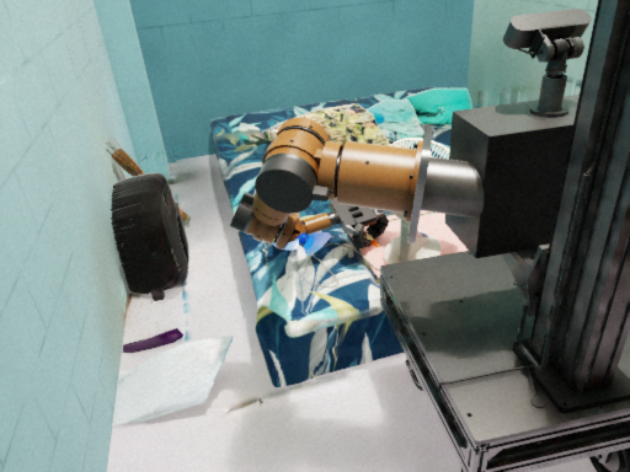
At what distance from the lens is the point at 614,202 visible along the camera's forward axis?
80.5 centimetres

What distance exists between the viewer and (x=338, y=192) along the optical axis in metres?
1.02

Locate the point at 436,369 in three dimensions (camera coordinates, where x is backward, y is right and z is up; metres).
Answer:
(-1.097, 0.263, -0.290)

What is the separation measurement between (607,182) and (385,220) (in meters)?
0.92

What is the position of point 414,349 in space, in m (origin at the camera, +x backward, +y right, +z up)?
(-1.293, 0.253, -0.291)

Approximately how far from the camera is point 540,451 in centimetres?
102.3

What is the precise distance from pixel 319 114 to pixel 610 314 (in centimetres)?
194.9

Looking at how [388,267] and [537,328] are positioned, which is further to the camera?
[388,267]

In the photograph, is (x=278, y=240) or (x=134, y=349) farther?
(x=134, y=349)

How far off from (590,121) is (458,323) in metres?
0.58

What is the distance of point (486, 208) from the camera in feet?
3.24

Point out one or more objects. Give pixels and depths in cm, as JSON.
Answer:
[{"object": "dark purple slab", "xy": [144, 343], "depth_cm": 180.1}, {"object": "black backpack", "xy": [144, 209], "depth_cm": 190.5}, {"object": "white angular block", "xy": [171, 384], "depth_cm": 151.7}, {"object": "twig broom", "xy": [122, 159], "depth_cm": 222.1}]

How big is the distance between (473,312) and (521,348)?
0.624 ft

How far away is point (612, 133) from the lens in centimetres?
78.7

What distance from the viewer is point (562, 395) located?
0.99m

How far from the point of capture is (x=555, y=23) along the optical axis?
0.94 m

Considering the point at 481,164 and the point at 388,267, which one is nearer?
the point at 481,164

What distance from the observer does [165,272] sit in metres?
1.96
